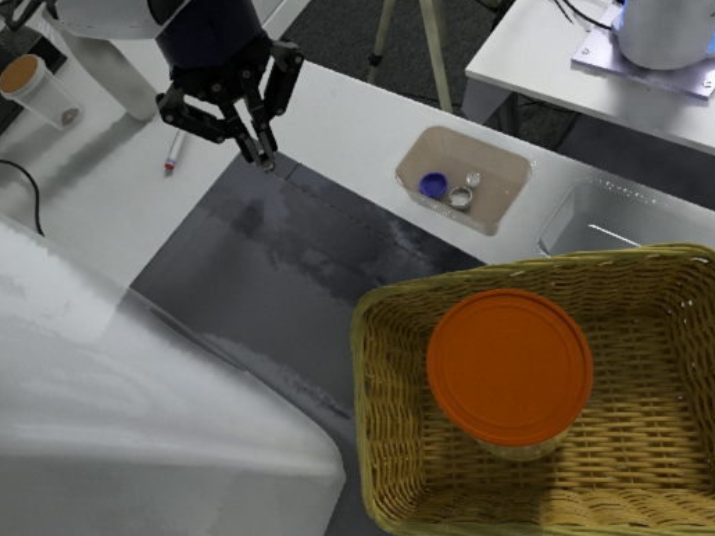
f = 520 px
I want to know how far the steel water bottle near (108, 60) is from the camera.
Around 35.1 inches.
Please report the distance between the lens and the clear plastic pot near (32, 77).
The clear plastic pot near (32, 77) sits about 38.0 inches away.
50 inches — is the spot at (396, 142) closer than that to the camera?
Yes
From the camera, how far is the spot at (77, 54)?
Looks like 34.2 inches.
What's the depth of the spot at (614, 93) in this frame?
That's 37.0 inches.
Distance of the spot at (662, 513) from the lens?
Roughly 11.5 inches from the viewpoint.
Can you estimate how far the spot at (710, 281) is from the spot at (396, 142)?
Just about 21.6 inches.
